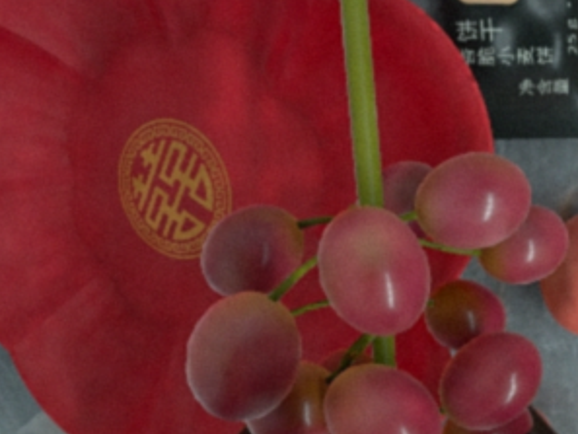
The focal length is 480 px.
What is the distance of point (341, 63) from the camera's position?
0.133 metres

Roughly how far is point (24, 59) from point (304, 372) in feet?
0.642

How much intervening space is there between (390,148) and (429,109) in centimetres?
2.5

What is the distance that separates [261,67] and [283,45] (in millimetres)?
19

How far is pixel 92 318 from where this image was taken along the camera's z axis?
228 mm

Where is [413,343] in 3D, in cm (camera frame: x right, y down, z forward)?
(3.6, 3.7, 13.3)

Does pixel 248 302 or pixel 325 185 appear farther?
pixel 325 185

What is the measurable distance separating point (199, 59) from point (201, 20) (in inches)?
0.60

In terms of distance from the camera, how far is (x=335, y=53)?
0.430ft

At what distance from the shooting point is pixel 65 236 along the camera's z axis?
229 millimetres

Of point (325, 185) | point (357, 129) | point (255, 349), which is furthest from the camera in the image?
point (325, 185)

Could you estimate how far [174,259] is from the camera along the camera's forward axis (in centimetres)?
20.8

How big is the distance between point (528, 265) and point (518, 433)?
3.1 cm

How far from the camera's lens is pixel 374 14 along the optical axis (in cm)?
10.4

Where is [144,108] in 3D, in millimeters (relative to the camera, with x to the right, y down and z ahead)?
(-61, -45, 192)

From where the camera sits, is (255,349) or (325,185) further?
(325,185)

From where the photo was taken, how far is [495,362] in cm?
6.2

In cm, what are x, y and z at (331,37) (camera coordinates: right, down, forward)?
(1.1, -5.0, 12.6)

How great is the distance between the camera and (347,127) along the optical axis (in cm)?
15.0

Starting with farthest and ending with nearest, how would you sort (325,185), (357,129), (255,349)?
(325,185)
(357,129)
(255,349)

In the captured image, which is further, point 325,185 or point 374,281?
point 325,185

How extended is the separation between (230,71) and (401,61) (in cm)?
8.0

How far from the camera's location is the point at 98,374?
22.2 centimetres
